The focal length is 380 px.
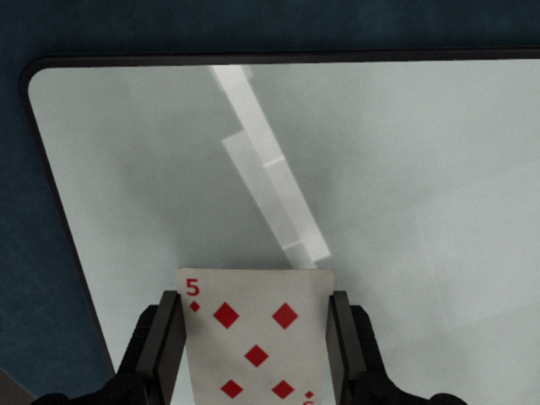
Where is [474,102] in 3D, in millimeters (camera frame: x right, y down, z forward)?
(79, -39, 147)

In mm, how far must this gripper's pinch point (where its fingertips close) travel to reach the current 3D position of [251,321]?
3

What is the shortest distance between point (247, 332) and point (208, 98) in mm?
91

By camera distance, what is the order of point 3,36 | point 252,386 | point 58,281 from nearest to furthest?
point 3,36, point 252,386, point 58,281

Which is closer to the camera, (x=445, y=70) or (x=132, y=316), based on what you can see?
(x=445, y=70)

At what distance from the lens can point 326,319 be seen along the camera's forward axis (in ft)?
0.476

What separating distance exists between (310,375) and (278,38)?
135 mm

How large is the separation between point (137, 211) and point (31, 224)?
5.2 centimetres

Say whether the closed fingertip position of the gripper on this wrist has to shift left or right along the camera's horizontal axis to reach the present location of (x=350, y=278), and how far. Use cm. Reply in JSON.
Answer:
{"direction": "right", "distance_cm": 4.6}

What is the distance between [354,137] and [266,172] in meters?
0.039

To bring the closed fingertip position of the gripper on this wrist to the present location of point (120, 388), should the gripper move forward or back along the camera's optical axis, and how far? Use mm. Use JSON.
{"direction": "back", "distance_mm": 43}

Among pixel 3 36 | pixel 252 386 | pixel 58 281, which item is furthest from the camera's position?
pixel 58 281

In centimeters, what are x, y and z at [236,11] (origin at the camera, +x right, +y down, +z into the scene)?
(-1.2, -6.7, 13.4)

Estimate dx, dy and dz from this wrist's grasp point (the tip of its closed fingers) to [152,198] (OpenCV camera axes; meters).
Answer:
(-0.045, -0.044, 0.016)

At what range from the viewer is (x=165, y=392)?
4.74 inches

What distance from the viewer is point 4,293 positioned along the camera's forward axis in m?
0.192

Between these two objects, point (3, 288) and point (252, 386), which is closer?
point (252, 386)

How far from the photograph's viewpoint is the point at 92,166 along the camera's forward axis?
0.155 m

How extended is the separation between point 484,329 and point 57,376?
24.6 centimetres

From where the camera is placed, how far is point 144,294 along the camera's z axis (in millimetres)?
188

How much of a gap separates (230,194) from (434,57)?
95 mm

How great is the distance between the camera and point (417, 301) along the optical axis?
19.7cm

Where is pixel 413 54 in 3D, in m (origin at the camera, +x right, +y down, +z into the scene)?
(0.052, -0.054, 0.137)

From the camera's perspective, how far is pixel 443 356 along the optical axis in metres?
0.219

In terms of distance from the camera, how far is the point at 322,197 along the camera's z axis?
16.5 centimetres

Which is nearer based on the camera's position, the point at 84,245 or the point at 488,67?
the point at 488,67

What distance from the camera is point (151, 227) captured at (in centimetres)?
17.0
